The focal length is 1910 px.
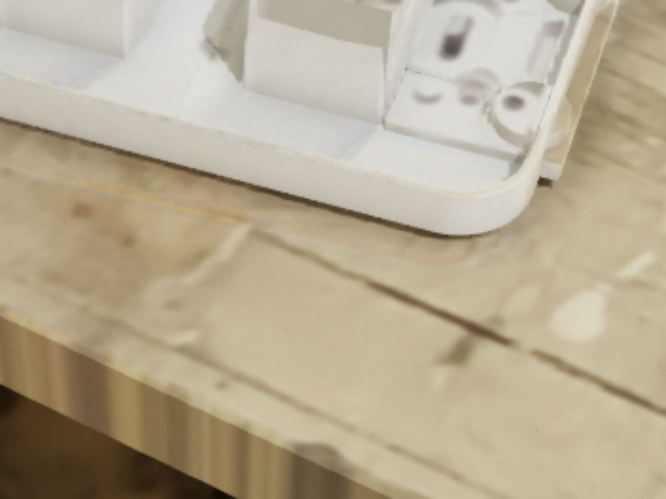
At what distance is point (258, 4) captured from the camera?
300 millimetres

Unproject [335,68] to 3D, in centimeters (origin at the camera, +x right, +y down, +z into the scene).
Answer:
(0.0, -2.9, 30.3)

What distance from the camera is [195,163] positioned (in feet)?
0.986

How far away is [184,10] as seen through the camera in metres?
0.323

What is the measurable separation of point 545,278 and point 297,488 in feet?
0.167

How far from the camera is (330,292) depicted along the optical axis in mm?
288

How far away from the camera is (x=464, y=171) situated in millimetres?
301

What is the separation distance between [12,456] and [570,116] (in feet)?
3.004

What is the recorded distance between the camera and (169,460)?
0.286 m

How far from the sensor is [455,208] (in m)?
0.290

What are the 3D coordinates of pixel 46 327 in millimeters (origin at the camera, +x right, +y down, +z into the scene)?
(-42, 12, 280)

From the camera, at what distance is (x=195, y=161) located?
300mm

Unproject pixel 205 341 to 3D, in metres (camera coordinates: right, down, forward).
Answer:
(-0.019, 0.013, 0.280)

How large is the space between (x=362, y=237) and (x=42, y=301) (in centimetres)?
5.0

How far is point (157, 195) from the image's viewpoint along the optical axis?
300 mm
